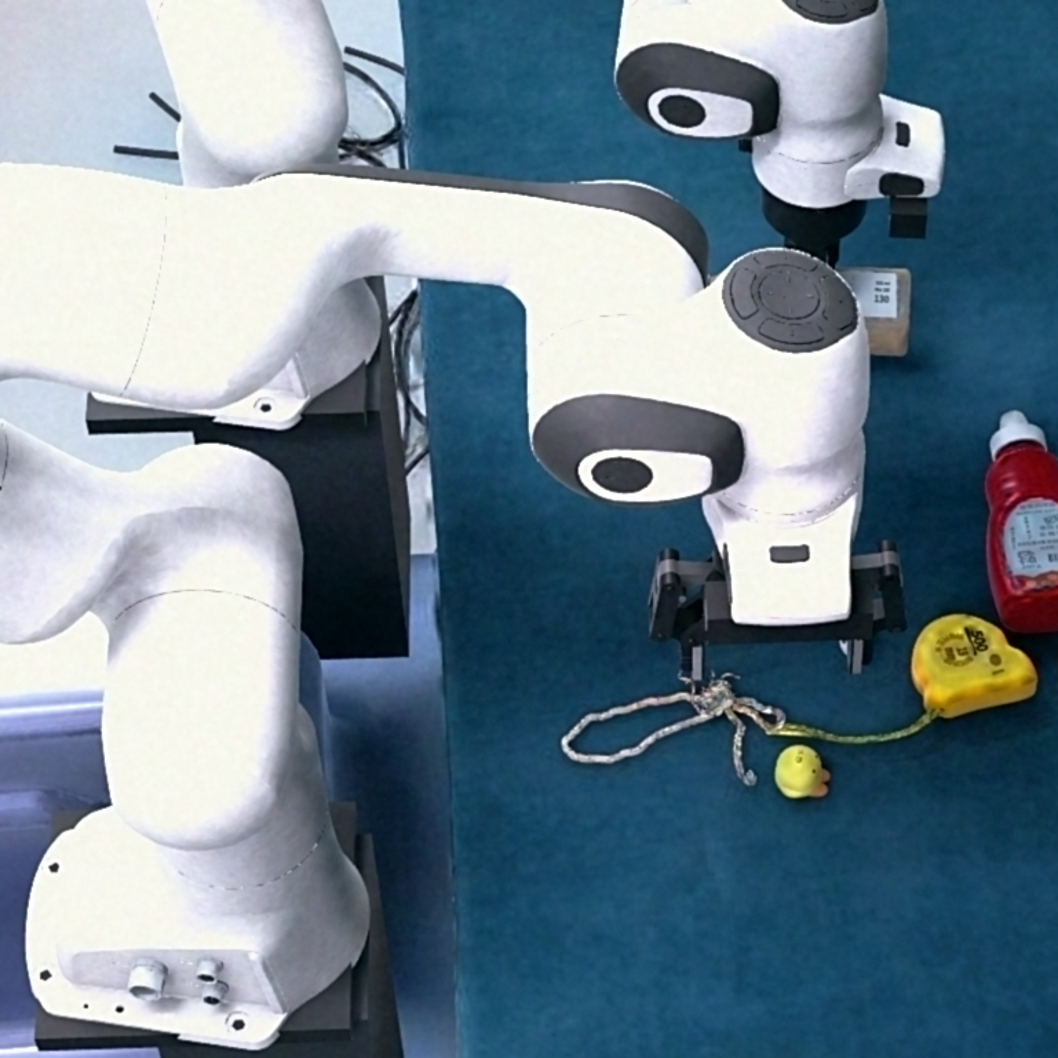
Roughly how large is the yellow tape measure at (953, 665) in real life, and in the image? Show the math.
Real size ≈ 7.5 cm
Opposite edges: (912, 676), (1018, 649)
Size in the image = √((1018 − 912)² + (676 − 649)²) = 109 px
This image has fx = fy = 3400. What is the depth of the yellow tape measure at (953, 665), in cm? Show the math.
Depth = focal length × real size ÷ size in the image = 3400 × 7.5 ÷ 109 = 233.9 cm
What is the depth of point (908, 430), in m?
2.493
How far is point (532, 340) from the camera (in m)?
1.792
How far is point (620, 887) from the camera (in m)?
2.270
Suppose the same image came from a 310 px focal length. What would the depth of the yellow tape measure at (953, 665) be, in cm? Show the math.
Depth = focal length × real size ÷ size in the image = 310 × 7.5 ÷ 109 = 21.3 cm
